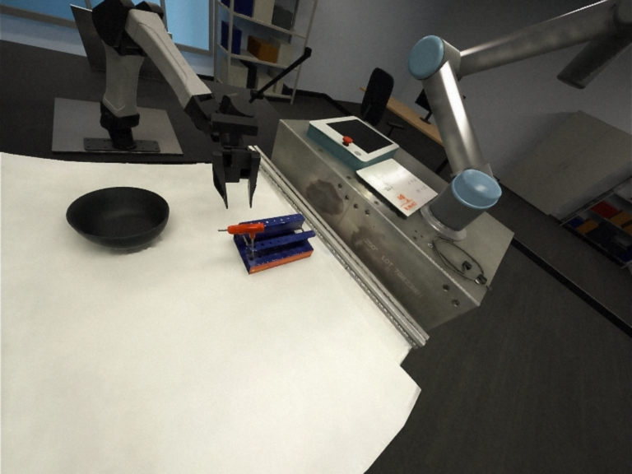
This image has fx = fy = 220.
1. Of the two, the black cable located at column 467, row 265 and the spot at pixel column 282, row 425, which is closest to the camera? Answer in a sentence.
Measured from the camera, the closer of the black cable located at column 467, row 265 and the spot at pixel column 282, row 425 is the spot at pixel column 282, row 425.
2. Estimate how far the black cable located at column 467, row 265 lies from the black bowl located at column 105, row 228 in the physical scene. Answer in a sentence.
Going straight from the black bowl located at column 105, row 228 to the black cable located at column 467, row 265 covers 0.864 m.
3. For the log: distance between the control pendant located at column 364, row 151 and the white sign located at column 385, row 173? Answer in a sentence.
The control pendant located at column 364, row 151 and the white sign located at column 385, row 173 are 0.099 m apart.
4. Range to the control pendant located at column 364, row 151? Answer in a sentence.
The camera sees the control pendant located at column 364, row 151 at a depth of 0.707 m.
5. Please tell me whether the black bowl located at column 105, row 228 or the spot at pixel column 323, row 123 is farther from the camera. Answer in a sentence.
Between the black bowl located at column 105, row 228 and the spot at pixel column 323, row 123, the one lying at greater depth is the spot at pixel column 323, row 123.
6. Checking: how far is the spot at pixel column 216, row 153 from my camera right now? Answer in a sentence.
The spot at pixel column 216, row 153 appears at a camera distance of 0.459 m.
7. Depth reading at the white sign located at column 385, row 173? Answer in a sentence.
Seen from the camera, the white sign located at column 385, row 173 lies at a depth of 0.699 m.
